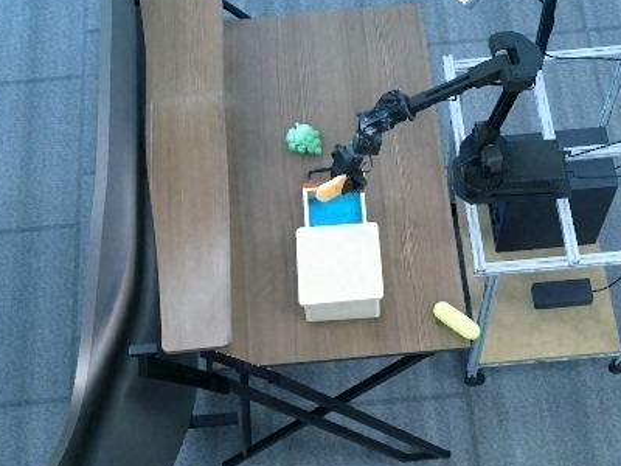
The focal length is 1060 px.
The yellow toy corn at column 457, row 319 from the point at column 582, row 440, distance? About 0.8 m apart.
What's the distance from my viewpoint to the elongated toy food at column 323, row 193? 1.9 m from the camera.
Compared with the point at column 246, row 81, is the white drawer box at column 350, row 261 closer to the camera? yes
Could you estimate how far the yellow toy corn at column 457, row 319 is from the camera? Roughly 1.9 m.
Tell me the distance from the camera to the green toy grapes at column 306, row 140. 2.1 m or so.
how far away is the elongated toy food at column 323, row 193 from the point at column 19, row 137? Just about 1.4 m.
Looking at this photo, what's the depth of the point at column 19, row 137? 3.1 m from the camera.
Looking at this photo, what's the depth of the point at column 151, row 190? Around 2.0 m.
